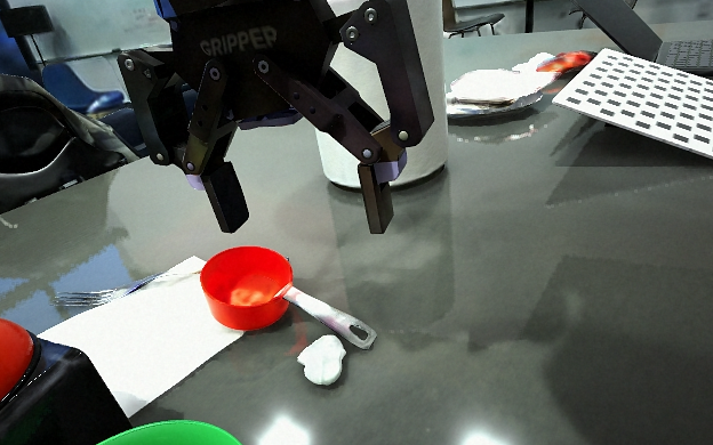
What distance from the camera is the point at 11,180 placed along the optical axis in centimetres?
75.4

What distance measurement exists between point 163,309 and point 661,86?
27.40 inches

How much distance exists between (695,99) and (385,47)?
62.4cm

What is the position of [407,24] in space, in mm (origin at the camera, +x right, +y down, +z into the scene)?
(21, -81, 180)

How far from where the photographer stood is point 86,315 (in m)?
0.393

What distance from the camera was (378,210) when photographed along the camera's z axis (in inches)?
8.30

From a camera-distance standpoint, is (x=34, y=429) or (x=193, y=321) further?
(x=193, y=321)

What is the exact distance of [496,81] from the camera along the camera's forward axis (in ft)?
2.569

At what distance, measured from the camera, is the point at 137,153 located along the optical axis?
37.81 inches

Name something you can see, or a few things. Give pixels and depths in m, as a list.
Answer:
- crumpled tissue [315, 357]: 0.290 m
- silver fork [122, 293]: 0.415 m
- plate [480, 104]: 0.718 m
- red measuring cup [257, 286]: 0.376 m

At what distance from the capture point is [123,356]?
0.336 metres

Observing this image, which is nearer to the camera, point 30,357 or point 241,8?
point 241,8

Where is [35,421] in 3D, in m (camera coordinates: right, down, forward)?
(-0.156, 0.097, 0.209)

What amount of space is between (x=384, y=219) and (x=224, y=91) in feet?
0.314

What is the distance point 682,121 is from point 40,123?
102.9 centimetres

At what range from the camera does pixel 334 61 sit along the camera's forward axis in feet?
1.519

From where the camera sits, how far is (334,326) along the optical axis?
0.315 meters
